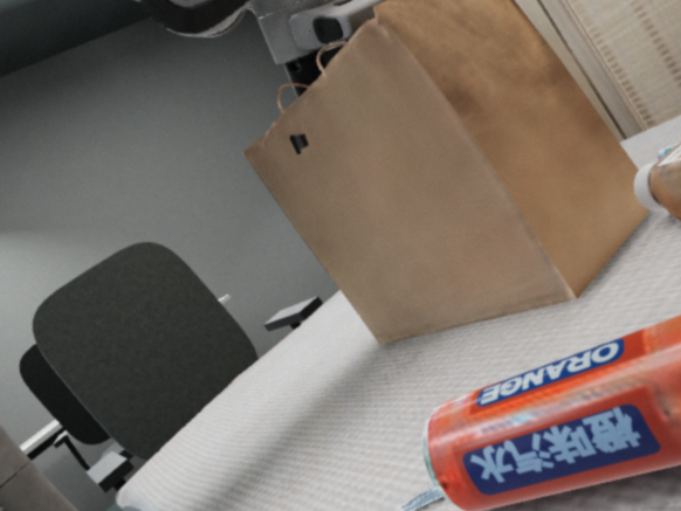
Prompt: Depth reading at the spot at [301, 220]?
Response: Approx. 0.647m

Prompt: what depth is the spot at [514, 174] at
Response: Approx. 0.444m

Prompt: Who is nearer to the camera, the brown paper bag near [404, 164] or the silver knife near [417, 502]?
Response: The silver knife

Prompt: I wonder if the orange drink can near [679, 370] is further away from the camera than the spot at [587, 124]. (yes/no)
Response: No

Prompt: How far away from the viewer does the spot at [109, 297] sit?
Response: Approx. 1.645m

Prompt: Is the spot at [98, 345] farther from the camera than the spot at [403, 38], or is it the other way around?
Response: The spot at [98, 345]

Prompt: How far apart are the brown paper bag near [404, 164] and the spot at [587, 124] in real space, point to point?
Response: Approx. 0.167m

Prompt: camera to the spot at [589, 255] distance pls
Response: Approx. 0.463m

